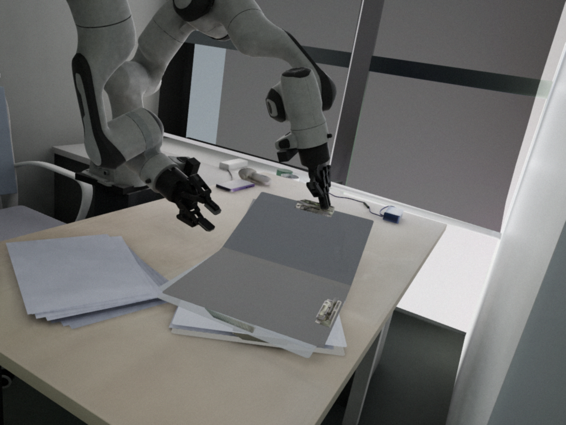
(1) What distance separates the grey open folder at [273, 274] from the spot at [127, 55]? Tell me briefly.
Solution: approx 0.55 m
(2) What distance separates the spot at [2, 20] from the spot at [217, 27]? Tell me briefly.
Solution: approx 1.11 m
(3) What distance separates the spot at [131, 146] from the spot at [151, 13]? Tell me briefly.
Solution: approx 1.78 m
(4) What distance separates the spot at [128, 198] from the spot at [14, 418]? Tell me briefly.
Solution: approx 0.80 m
